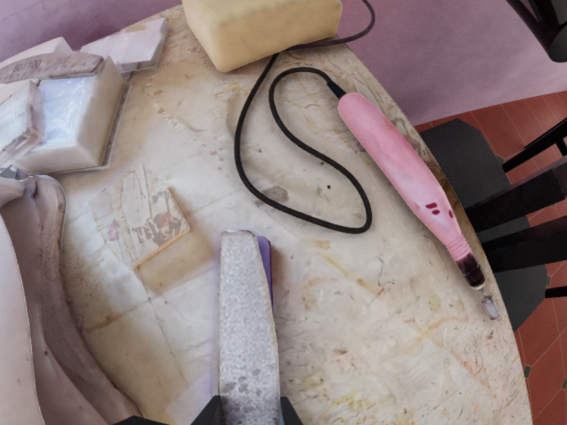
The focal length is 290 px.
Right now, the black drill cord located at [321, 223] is 99mm from the gripper tips.
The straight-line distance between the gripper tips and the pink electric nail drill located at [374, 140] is 151mm.
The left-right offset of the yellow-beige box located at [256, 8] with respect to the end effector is 1mm to the right.
